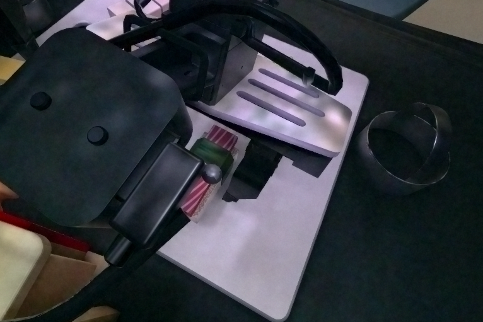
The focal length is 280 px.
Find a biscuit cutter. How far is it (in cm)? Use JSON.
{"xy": [364, 162], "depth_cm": 26.7}
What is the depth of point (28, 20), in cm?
32.2
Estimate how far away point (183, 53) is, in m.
0.107
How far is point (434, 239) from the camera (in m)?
0.254
